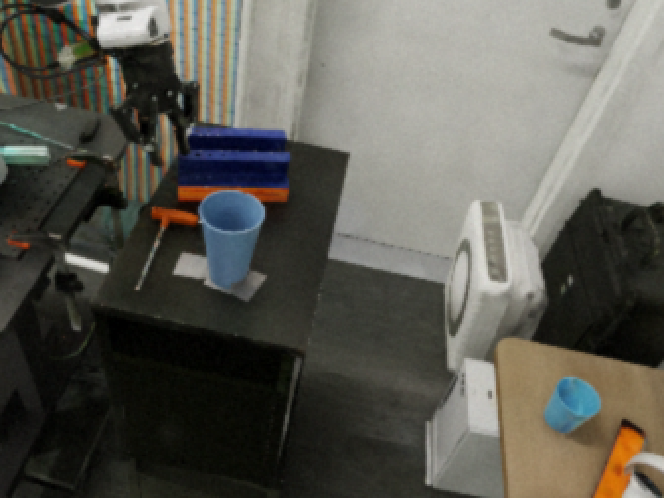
Input: What's the camera depth reading for the air purifier near column 497, row 307, in m? Just the number.
Output: 1.7
Input: Tell me how far into the scene the light blue tall cup near column 240, row 212 sits, measured from the camera. Report lengths in m. Just the number.
Output: 0.9
Input: With the gripper opened to 0.05 meters, will the light blue tall cup near column 240, row 212 fit between the fingers? (Y/N)
Output: N
